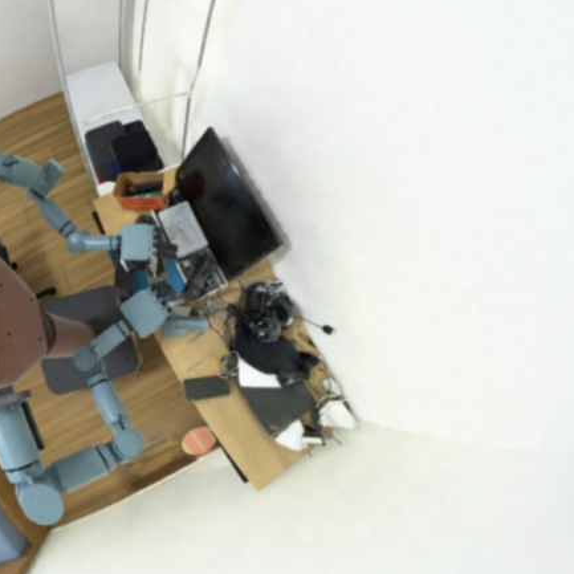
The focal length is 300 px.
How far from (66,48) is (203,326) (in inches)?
67.53

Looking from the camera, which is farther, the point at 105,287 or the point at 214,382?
the point at 105,287

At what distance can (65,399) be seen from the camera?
4.313 feet

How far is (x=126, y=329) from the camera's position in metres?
0.69

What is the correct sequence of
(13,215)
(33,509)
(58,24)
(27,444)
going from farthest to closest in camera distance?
(13,215) > (58,24) > (27,444) > (33,509)

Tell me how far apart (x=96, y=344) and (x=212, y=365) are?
440 millimetres

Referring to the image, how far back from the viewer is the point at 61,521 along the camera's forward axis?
42.59 inches

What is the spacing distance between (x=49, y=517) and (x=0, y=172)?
2.602 feet

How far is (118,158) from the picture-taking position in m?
1.00

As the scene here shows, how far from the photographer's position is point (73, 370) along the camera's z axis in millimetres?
1165

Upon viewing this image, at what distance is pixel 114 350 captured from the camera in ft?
4.17

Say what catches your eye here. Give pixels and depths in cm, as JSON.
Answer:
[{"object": "white sheet", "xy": [248, 374], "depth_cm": 99.2}, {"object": "white keyboard", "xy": [191, 260], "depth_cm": 102.3}, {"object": "black monitor", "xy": [227, 222], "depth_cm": 97.0}, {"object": "black headset", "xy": [283, 313], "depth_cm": 104.9}, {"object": "black cloth bag", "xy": [263, 358], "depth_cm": 100.5}, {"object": "dark grey laptop", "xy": [263, 406], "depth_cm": 99.4}]

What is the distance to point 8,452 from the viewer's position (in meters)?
0.33

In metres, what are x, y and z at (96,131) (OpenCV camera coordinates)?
(-0.842, -0.682, 1.014)

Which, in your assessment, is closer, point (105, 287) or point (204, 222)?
point (204, 222)

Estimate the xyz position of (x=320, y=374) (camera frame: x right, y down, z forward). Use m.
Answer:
(0.132, 0.345, 1.149)

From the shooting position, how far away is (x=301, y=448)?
1029 mm

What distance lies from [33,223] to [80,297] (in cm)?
75.7
